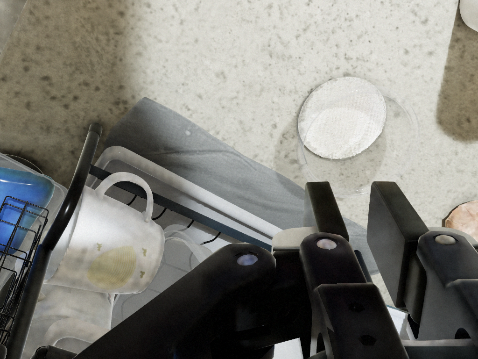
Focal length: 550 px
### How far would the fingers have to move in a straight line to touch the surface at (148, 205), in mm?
431 millimeters

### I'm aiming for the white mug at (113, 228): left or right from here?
Left

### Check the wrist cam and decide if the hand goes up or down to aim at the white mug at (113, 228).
Down

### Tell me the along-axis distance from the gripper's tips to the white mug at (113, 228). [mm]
331 millimeters

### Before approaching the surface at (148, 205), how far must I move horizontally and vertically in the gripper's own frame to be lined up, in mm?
Left by 130 millimeters; down by 177 millimeters

